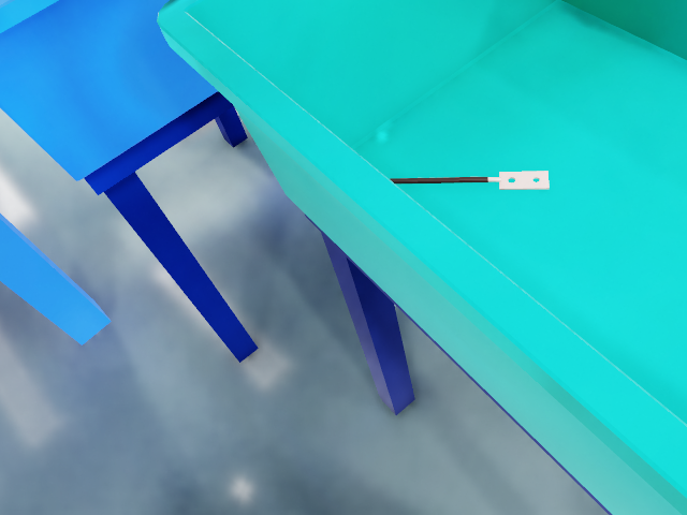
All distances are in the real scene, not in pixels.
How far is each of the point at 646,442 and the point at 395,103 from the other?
31.1cm

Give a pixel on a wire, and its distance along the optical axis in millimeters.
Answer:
(522, 180), 377 millimeters

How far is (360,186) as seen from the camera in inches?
8.42

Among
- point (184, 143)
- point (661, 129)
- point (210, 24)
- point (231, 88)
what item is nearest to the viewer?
point (231, 88)

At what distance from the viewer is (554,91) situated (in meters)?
0.41

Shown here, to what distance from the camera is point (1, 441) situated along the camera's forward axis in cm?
78.8

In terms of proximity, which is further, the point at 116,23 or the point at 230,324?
the point at 230,324

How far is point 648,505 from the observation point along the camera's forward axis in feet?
0.71

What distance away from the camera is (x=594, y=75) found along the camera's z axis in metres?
0.42

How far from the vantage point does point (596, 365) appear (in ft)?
0.54

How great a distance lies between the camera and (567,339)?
0.17 m

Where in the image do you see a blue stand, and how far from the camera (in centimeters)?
(121, 178), 49.3 centimeters

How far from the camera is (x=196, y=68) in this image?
0.920 ft

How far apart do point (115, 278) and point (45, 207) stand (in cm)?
22.1

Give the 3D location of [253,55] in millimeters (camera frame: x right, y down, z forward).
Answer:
(-49, -110, 330)

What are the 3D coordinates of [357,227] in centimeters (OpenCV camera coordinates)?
(0.7, -1.4, 29.5)

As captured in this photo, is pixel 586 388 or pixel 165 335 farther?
pixel 165 335

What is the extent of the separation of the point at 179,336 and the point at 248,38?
0.58m

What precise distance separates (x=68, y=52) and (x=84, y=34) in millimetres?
15
